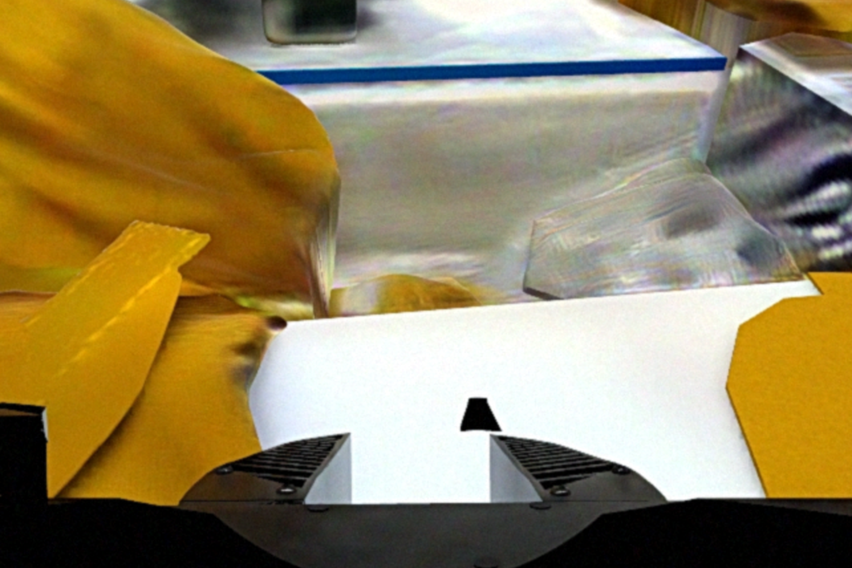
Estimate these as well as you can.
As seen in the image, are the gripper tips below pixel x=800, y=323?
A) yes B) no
A

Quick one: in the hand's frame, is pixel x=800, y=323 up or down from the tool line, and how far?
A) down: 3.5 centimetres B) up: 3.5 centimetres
B

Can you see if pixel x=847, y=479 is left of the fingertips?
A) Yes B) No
B

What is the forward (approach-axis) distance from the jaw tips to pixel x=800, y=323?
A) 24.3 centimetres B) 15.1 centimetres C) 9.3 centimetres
B

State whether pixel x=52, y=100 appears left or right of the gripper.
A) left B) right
A

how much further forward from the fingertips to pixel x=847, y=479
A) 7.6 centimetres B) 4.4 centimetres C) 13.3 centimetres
A

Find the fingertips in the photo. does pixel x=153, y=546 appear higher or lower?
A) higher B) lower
B

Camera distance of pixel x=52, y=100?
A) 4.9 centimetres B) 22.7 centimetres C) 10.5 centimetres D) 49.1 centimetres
D

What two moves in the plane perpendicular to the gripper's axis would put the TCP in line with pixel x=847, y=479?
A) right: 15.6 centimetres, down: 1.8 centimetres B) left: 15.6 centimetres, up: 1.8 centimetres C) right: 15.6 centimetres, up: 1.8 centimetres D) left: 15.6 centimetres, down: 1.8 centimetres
A

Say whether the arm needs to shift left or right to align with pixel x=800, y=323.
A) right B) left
A

